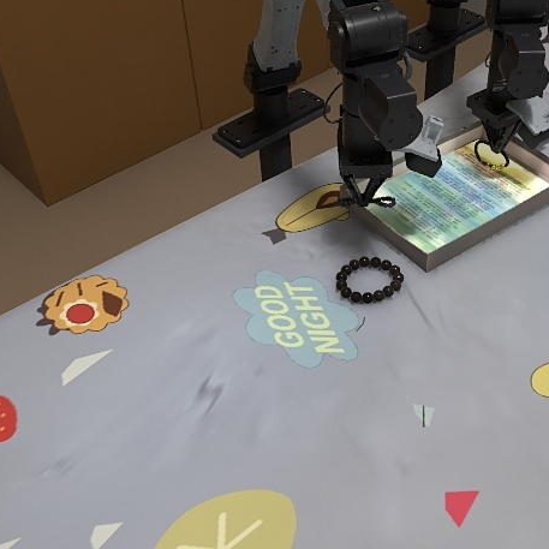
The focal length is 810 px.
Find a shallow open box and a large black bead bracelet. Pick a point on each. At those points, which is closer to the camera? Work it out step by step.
Shallow open box: at (541, 161), depth ≈ 125.7 cm
Large black bead bracelet: at (354, 298), depth ≈ 104.4 cm
Compare the depths: 104.4 < 125.7
Closer: large black bead bracelet
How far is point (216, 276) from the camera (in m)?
1.094
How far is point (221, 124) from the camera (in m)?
2.366
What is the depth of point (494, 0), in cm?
108.7
